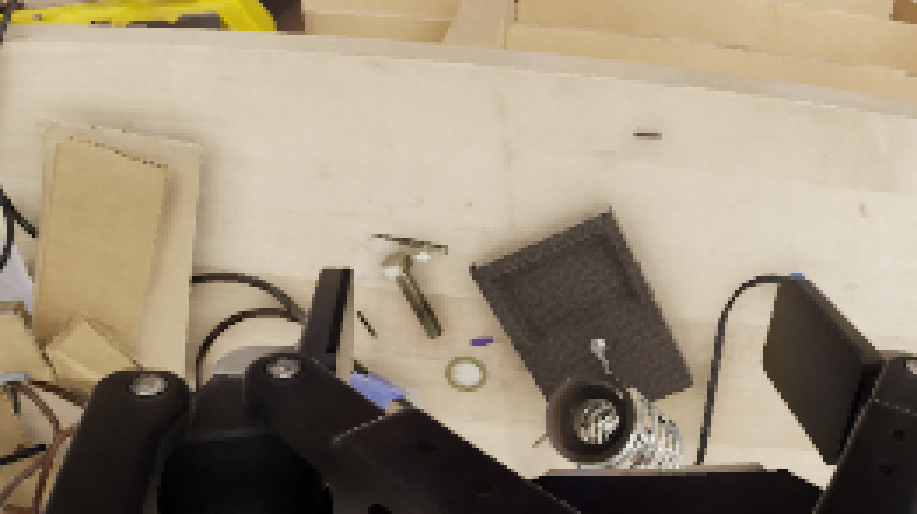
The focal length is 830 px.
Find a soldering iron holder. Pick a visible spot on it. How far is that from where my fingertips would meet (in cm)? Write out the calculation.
Where the fingertips would meet: at (561, 290), depth ≈ 17.1 cm
Soldering iron holder: at (603, 340), depth ≈ 45.1 cm
Forward = object depth − fingertip depth = 45.1 − 17.1 = 28.0 cm
Right of the fingertips ≈ 7.1 cm
Down from the fingertips ≈ 5.5 cm
Straight-line distance = √(forward² + right² + down²) = √(28.0² + 7.1² + 5.5²) = 29.4 cm
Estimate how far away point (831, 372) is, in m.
0.13
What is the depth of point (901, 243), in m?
0.42
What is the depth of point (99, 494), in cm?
8.3
